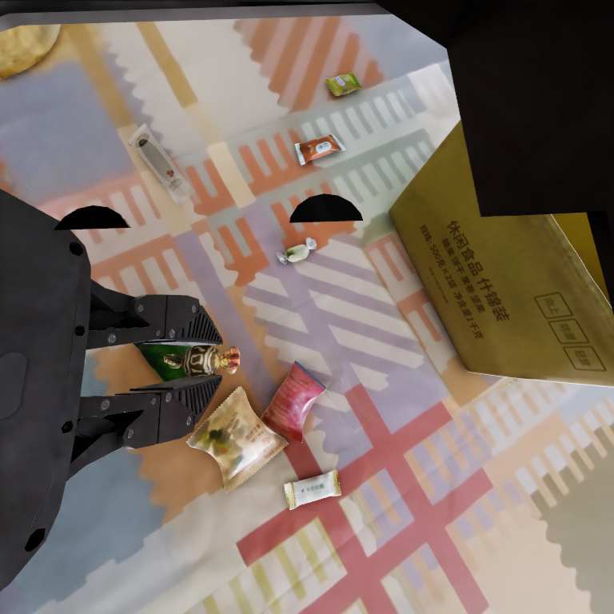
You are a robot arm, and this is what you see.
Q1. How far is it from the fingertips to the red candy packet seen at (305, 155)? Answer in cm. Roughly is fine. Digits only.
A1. 29

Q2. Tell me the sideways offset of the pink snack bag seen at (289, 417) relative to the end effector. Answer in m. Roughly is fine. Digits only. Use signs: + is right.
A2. 0.06

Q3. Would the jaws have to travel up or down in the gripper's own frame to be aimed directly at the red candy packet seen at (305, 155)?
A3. up

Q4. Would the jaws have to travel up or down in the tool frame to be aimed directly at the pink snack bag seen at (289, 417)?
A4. down

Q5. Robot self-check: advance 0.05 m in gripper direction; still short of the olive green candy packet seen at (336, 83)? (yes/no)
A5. Yes.

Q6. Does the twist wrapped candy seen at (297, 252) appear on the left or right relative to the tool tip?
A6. right

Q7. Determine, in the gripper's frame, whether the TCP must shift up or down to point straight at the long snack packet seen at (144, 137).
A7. up

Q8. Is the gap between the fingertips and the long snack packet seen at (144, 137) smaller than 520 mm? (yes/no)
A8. Yes.

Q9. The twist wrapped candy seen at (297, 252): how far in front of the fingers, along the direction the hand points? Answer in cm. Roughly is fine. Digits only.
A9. 8

